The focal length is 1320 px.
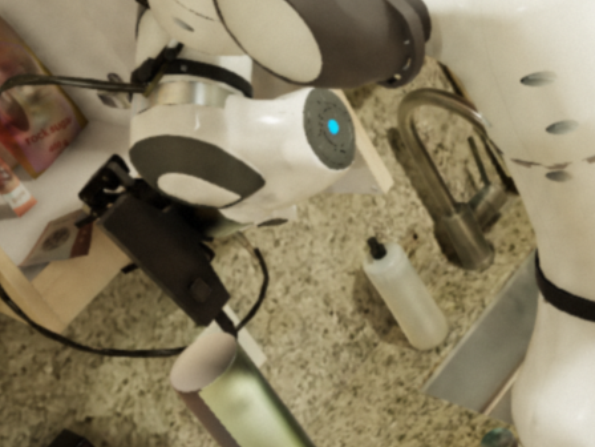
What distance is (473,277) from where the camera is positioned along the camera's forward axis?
2.06 metres

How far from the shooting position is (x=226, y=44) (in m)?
0.84

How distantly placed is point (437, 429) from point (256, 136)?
0.92 metres

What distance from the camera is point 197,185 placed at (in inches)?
41.25

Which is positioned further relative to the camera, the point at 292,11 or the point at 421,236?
the point at 421,236

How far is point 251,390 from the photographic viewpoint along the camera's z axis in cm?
46.1

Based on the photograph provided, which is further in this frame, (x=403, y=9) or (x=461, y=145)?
(x=461, y=145)

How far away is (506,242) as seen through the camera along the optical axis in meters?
2.09

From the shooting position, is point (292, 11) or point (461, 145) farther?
point (461, 145)

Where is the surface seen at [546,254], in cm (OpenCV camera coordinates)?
(14.2, 1.8, 75.8)

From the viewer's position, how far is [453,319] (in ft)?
6.60

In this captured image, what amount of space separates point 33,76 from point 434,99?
0.89 metres

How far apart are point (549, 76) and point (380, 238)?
1370 mm

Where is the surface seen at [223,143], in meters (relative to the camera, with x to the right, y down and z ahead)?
(-0.057, -0.062, 1.029)

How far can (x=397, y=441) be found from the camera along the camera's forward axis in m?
1.88

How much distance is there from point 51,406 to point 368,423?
1.589 feet

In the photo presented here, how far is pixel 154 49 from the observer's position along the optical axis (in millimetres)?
1053
